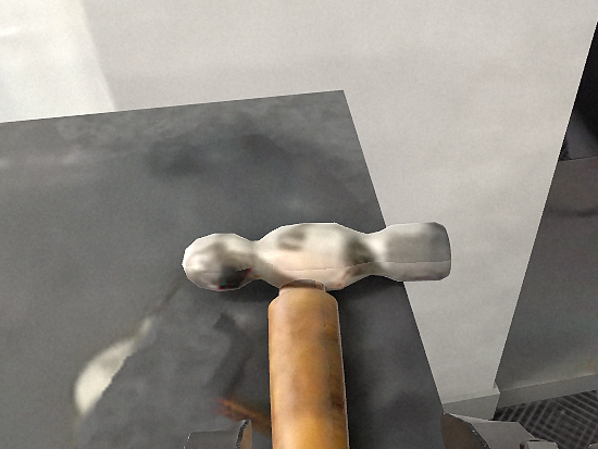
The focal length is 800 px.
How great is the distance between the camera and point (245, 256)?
315 mm

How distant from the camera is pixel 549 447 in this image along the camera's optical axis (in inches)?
5.92

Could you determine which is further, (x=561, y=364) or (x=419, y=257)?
(x=561, y=364)

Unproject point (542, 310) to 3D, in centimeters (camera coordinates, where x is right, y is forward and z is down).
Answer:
(42.9, 141.4, 15.2)

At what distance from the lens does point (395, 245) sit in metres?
0.320

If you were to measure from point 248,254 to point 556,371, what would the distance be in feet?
3.689

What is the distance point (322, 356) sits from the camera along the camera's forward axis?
0.283 m

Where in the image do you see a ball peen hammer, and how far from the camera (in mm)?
[325,252], 314 mm

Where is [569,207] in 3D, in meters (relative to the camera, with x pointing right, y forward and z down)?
(0.539, 1.601, -0.035)

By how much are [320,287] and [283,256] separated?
0.019 metres

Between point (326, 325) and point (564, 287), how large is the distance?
49.27 inches

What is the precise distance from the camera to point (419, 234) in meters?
0.323

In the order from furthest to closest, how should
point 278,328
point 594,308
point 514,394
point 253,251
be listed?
point 594,308 > point 514,394 > point 253,251 > point 278,328

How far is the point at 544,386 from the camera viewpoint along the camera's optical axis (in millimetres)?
1315

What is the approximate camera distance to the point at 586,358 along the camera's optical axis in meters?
1.342

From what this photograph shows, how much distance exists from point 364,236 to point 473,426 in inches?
5.56

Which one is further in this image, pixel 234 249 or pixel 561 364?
pixel 561 364

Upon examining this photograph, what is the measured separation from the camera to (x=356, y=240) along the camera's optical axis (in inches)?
12.62
